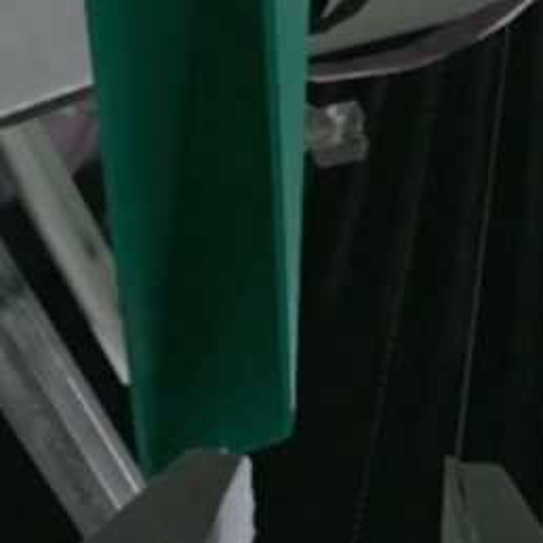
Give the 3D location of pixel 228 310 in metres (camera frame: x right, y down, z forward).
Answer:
(-0.005, 0.004, 0.172)

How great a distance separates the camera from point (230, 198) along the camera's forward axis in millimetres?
185

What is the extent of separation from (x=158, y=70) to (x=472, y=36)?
0.36 metres

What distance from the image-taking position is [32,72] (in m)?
0.56

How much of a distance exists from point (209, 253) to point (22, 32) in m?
0.39

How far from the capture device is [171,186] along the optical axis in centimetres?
17.7

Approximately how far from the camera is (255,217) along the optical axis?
0.18 m

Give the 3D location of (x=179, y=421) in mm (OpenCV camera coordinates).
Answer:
(-10, 16, 165)

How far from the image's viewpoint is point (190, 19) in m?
0.20

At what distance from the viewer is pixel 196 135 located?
0.20 metres

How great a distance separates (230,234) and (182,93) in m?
0.02

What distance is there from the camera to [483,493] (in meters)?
0.13

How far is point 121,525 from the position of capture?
122 millimetres

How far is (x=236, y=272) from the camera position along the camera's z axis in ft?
0.58

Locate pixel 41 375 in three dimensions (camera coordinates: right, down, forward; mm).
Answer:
(-163, 74, 1111)
